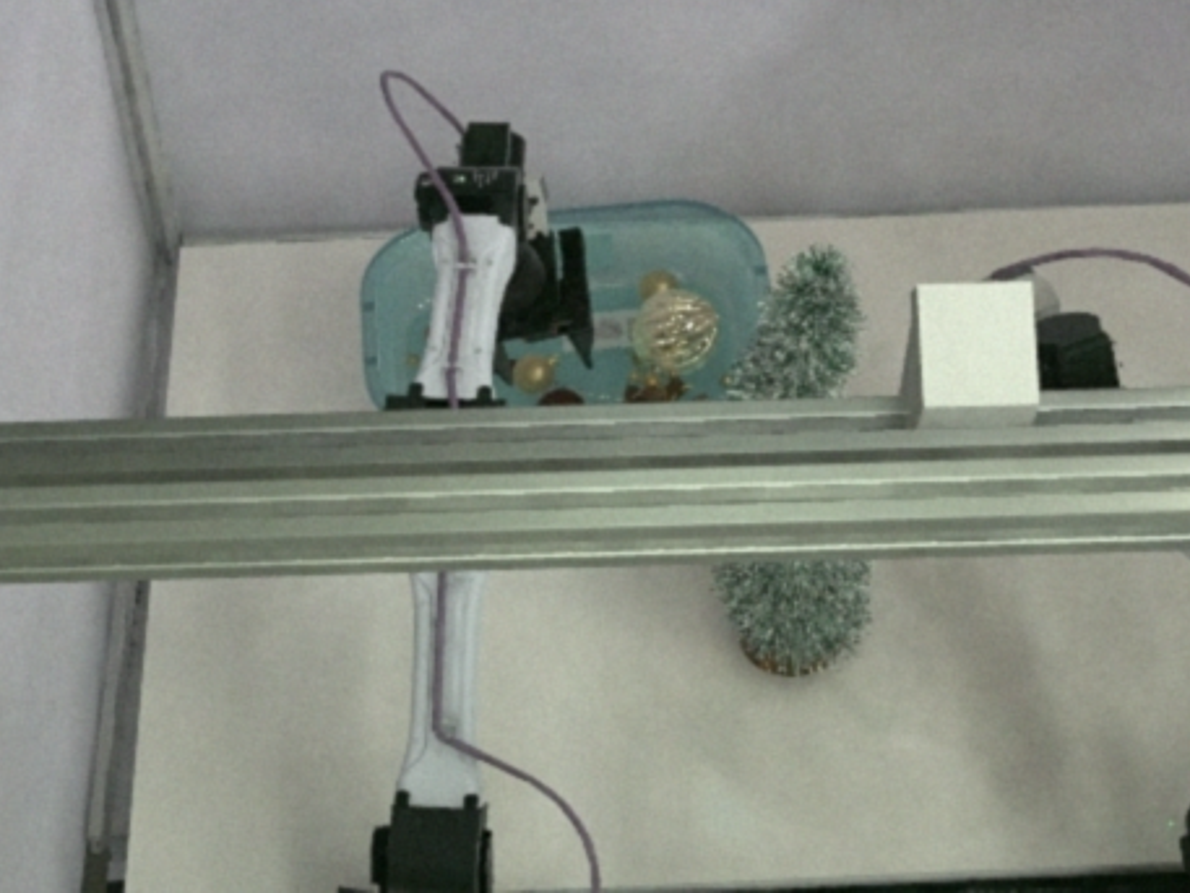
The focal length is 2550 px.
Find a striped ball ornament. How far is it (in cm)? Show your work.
Location: (665, 316)
Edges: (633, 331), (718, 331)
Size in pixels = 718 − 633 = 85 px
True size ≈ 7.7 cm
Depth = focal length × true size / size in pixels = 2550 × 7.7 / 85 = 231.0 cm
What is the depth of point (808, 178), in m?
2.488
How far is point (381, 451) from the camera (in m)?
1.113
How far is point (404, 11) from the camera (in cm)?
231.4
